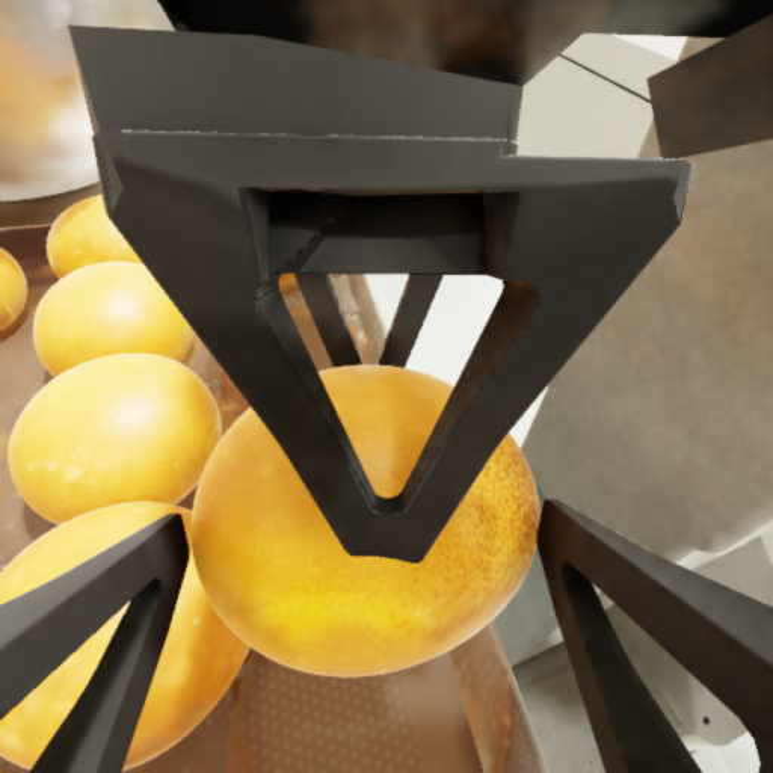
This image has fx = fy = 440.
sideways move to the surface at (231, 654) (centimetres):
left: 5.3
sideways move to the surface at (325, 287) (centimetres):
left: 1.4
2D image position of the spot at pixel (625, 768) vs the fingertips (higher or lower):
lower
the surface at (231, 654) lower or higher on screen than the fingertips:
lower
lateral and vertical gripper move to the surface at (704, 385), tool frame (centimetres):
right: 19.4, down: 3.0
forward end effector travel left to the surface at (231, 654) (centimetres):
2.5
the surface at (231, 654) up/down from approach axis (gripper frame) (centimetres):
down: 8.5
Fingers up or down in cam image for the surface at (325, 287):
up
